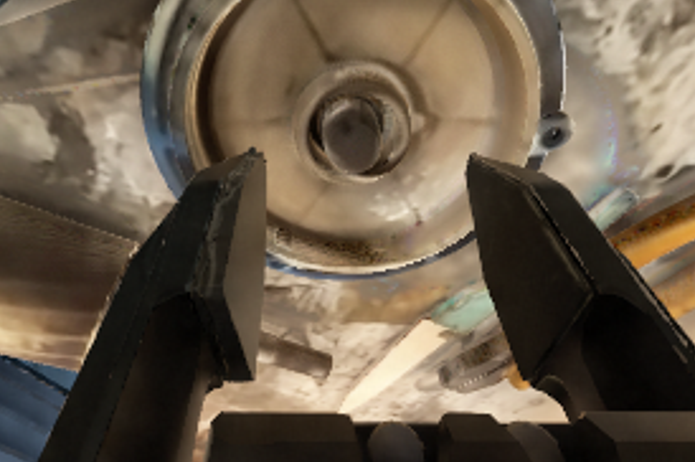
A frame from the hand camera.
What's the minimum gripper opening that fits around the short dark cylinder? 15mm.
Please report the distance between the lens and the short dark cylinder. 106mm.
